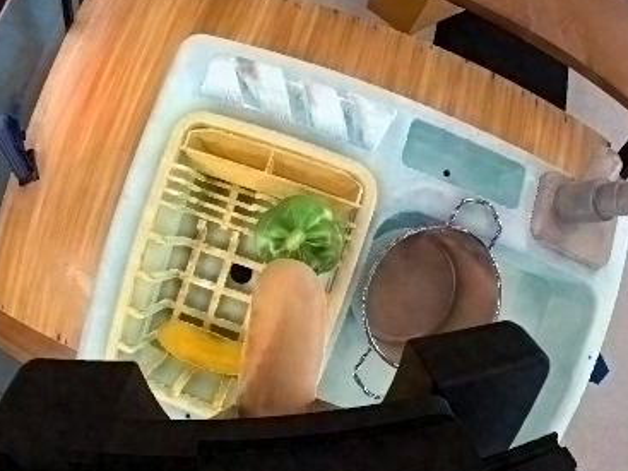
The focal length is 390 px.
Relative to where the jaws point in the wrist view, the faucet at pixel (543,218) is 2 inches up.
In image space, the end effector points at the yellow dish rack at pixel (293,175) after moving up.
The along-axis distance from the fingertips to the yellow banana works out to 4 inches.
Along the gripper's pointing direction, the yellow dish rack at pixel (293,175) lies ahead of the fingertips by 6 inches.
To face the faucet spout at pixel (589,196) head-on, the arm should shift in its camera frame up.
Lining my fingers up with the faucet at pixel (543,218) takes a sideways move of 7 inches to the right.
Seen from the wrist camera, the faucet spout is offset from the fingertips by 8 inches to the right.
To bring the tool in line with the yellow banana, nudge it left.
